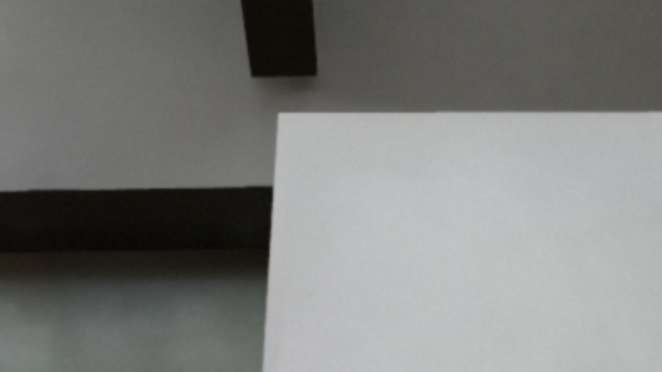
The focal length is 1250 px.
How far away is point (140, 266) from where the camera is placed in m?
1.287

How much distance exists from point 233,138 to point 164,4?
0.201 meters

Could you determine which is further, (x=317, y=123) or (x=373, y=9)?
(x=373, y=9)

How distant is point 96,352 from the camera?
4.042ft

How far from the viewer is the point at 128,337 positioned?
124.0 centimetres

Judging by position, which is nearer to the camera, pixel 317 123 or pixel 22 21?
pixel 317 123

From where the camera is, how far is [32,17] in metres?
1.337

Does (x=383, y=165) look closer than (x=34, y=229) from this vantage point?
Yes

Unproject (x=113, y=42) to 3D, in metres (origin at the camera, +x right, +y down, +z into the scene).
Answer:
(-0.229, -0.151, 1.313)

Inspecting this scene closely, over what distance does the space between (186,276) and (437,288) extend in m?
0.909

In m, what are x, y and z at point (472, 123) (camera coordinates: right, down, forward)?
(0.048, -0.021, 0.425)

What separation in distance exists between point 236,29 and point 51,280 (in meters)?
0.325

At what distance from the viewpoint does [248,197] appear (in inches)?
47.89

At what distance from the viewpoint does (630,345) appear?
375mm

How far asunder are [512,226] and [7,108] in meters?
0.953

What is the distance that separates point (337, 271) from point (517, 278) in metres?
0.057

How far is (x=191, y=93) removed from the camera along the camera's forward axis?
4.166ft

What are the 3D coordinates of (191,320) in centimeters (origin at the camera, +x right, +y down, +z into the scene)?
(-14.0, 13.5, 124.9)

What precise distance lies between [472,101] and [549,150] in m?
0.839

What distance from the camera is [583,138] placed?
420mm

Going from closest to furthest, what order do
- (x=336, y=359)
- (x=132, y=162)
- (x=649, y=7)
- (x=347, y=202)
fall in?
(x=336, y=359) → (x=347, y=202) → (x=132, y=162) → (x=649, y=7)

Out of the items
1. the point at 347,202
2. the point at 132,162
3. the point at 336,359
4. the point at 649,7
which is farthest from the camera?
the point at 649,7

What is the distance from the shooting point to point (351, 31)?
51.59 inches
